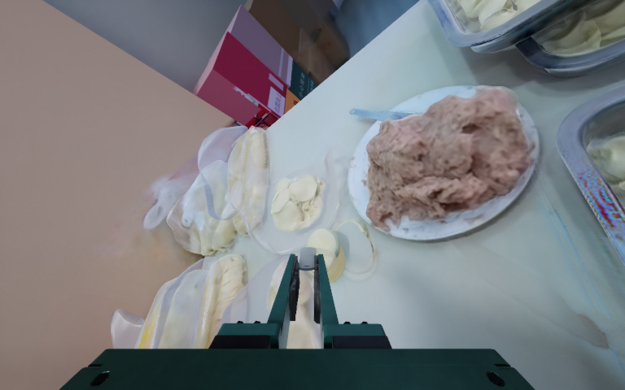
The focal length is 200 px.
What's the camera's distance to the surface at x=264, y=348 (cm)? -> 7.8 cm
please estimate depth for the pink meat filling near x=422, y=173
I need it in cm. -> 23.3 cm
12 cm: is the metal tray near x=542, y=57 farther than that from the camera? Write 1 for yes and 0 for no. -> 1
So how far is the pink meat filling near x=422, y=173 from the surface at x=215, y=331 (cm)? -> 49.9 cm
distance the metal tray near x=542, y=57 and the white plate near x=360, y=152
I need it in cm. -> 22.5 cm
